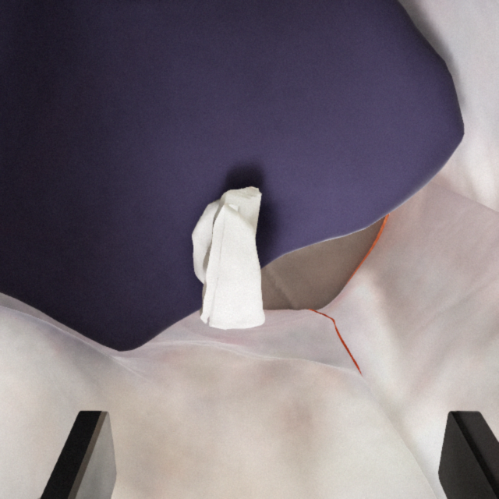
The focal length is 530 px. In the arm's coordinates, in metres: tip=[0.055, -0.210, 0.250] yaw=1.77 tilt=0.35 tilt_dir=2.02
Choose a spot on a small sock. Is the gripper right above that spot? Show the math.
Small sock: pixel (232, 295)
Spot straight below the gripper: (154, 232)
Gap right in the picture: about 0.039 m
Gap up in the picture: about -0.034 m
Picture right, in the arm's axes = (cos(yaw), sin(yaw)) = (cos(1.77), sin(1.77)) = (-0.198, 0.980)
Picture up, in the arm's axes = (-sin(yaw), cos(yaw)) = (-0.980, -0.198)
Move = gap right * picture right + gap up * picture up = 0.039 * (-0.198, 0.980) + (-0.034) * (-0.980, -0.198) = (0.026, 0.045) m
New position = tip + move = (0.055, -0.210) + (0.026, 0.045) = (0.081, -0.165) m
Length of the move = sqrt(0.026^2 + 0.045^2) = 0.052 m
Lined up (within 0.02 m)? 0.052 >= 0.02, so no
